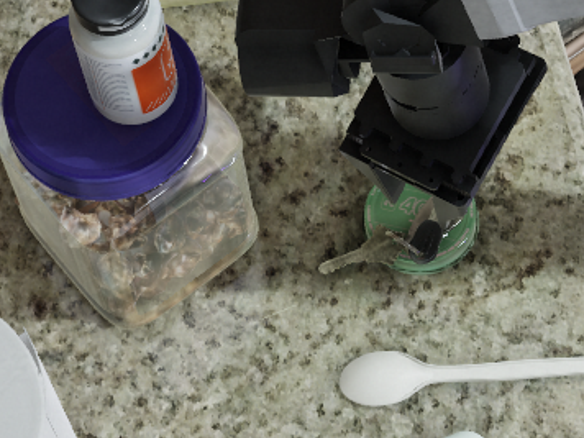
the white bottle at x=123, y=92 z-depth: 4 feet
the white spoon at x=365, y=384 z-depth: 5 feet
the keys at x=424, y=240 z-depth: 5 feet
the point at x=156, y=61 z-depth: 4 feet
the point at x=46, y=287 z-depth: 5 feet
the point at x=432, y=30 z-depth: 4 feet
